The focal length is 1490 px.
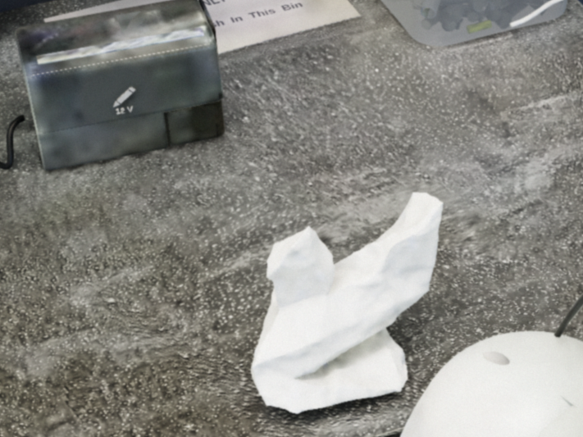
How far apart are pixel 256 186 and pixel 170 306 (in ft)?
0.496

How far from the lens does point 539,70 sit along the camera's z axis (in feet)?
4.314

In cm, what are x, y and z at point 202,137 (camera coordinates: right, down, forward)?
(-7.5, -6.8, 125.1)

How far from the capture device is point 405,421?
1010 mm

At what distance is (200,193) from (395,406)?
277 millimetres

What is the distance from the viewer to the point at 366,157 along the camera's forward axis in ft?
4.038

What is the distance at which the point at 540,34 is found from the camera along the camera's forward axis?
4.458ft

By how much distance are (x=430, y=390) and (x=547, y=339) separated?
4.9 centimetres

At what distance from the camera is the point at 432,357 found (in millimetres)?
1055

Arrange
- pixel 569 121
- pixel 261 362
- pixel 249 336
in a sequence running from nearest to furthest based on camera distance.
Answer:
1. pixel 261 362
2. pixel 249 336
3. pixel 569 121

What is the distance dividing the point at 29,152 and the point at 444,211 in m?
0.354

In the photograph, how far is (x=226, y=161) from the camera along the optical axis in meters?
1.235

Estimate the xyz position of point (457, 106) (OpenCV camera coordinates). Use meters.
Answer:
(0.142, -0.096, 1.280)

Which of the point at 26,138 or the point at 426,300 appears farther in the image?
the point at 26,138

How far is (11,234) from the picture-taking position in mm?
1173

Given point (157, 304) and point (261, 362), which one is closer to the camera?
point (261, 362)

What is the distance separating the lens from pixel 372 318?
1001mm
